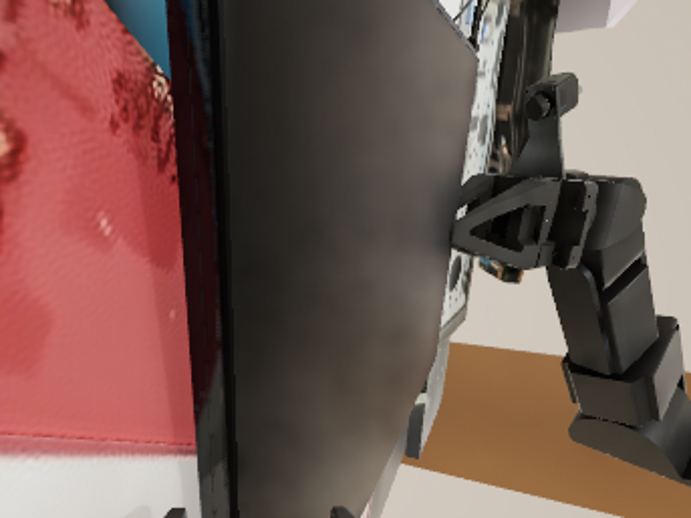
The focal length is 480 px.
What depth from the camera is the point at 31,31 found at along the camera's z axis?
68mm

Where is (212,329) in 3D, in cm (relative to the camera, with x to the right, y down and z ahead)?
(-2.7, 1.4, 9.0)

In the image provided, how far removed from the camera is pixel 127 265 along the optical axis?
86mm

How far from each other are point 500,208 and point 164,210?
33.1cm

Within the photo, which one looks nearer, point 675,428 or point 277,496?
point 277,496

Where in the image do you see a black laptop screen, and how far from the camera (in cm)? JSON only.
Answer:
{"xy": [381, 136], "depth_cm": 17.4}

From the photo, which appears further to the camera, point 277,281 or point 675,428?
point 675,428

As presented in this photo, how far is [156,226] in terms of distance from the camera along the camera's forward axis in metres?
0.09

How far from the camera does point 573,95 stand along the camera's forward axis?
0.43 meters

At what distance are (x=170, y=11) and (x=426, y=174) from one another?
0.19 metres

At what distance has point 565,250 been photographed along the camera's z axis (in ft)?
1.36

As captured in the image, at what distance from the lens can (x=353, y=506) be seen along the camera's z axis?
21.1 cm

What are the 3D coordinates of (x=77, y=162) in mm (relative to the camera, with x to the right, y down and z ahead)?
(-45, -16, 75)

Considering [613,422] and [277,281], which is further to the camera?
[613,422]

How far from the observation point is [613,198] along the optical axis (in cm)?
45.3

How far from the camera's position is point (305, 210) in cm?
11.9

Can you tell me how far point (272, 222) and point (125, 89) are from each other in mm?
37

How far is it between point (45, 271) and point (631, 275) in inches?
21.96
